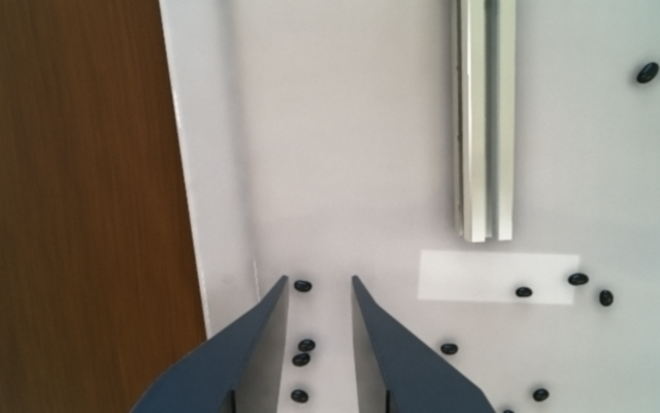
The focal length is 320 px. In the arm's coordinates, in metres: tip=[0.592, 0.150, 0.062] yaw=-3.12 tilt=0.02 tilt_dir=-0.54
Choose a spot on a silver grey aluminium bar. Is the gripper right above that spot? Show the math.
Silver grey aluminium bar: at (481, 69)
Spot straight below the gripper: (322, 265)
Error right in the picture: about 0.067 m
Error up in the picture: about 0.095 m
Picture right, in the arm's axes = (cos(yaw), sin(yaw)) = (cos(-3.12), sin(-3.12)) = (-1.000, -0.022)
Picture up, in the arm's axes = (-sin(yaw), cos(yaw)) = (0.022, -1.000)
Move = error right * picture right + error up * picture up = 0.067 * (-1.000, -0.022) + 0.095 * (0.022, -1.000) = (-0.065, -0.096) m
Goal = tip + move = (0.592, 0.150) + (-0.065, -0.096) = (0.527, 0.054) m
Length of the move = sqrt((-0.065)^2 + (-0.096)^2) = 0.116 m
Lined up (within 0.02 m)? 0.116 >= 0.02, so no
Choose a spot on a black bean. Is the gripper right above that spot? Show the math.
Black bean: at (650, 71)
Spot straight below the gripper: (322, 265)
Error right in the picture: about 0.151 m
Error up in the picture: about 0.097 m
Picture right, in the arm's axes = (cos(yaw), sin(yaw)) = (cos(-3.12), sin(-3.12)) = (-1.000, -0.022)
Picture up, in the arm's axes = (-sin(yaw), cos(yaw)) = (0.022, -1.000)
Move = error right * picture right + error up * picture up = 0.151 * (-1.000, -0.022) + 0.097 * (0.022, -1.000) = (-0.149, -0.100) m
Goal = tip + move = (0.592, 0.150) + (-0.149, -0.100) = (0.443, 0.050) m
Length of the move = sqrt((-0.149)^2 + (-0.100)^2) = 0.179 m
Lined up (within 0.02 m)? 0.179 >= 0.02, so no
